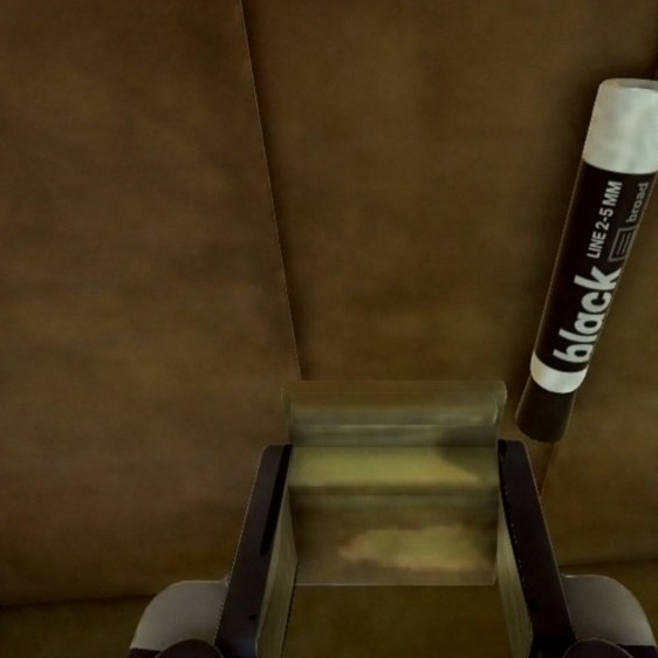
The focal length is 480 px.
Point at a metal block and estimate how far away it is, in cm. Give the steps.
Position in the image: (362, 464)
Edges: (288, 482), (498, 482)
Size in pixels = 498 - 288 = 210 px
Actual size ~ 4.1 cm
Depth = focal length * actual size / size in pixels = 480 * 4.1 / 210 = 9.4 cm
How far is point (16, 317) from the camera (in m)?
0.149
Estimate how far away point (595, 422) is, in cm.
19.0
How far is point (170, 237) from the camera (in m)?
0.136
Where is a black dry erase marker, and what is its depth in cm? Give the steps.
Position in the image: (568, 320)
Edges: (544, 387), (646, 79)
Size in pixels = sqrt((646 - 544)**2 + (387 - 79)**2) = 324 px
Actual size ~ 9.0 cm
Depth = focal length * actual size / size in pixels = 480 * 9.0 / 324 = 13.3 cm
